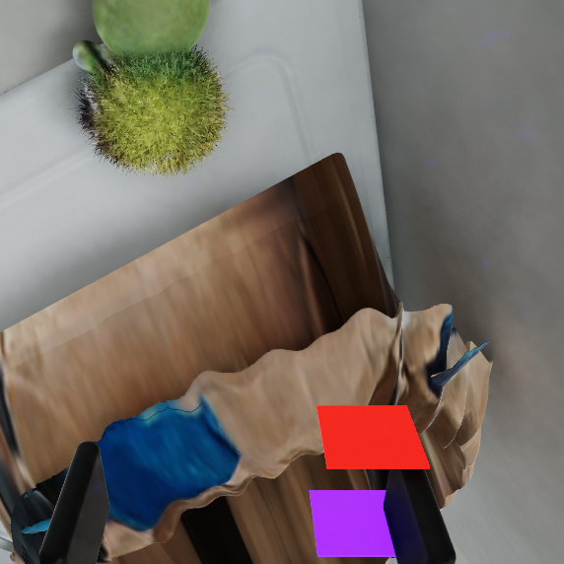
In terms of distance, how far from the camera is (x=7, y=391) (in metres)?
0.227

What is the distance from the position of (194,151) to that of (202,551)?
0.307 metres

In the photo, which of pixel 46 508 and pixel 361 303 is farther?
pixel 361 303

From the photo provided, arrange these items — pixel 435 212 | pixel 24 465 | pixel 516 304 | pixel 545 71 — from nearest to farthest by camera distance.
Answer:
pixel 545 71 < pixel 24 465 < pixel 516 304 < pixel 435 212

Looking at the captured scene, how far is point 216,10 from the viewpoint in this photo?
0.653 feet

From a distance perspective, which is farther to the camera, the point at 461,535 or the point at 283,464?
the point at 461,535

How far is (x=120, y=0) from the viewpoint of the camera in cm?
16.0

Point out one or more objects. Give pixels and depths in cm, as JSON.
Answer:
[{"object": "brown paper bag", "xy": [169, 264], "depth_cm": 25.0}]

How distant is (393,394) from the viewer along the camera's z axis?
0.218 meters

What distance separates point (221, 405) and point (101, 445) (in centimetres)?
4.5

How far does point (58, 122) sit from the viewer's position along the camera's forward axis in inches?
7.79

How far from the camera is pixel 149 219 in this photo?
0.245 metres

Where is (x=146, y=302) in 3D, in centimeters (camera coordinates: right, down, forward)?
(-6.0, 0.9, 24.1)

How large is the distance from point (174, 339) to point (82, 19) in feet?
0.408

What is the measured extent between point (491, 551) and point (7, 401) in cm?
48.1

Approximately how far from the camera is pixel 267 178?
0.262 meters

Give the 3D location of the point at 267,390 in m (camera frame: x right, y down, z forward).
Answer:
(-0.005, 0.039, 0.197)

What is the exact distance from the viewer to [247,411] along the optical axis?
7.69 inches
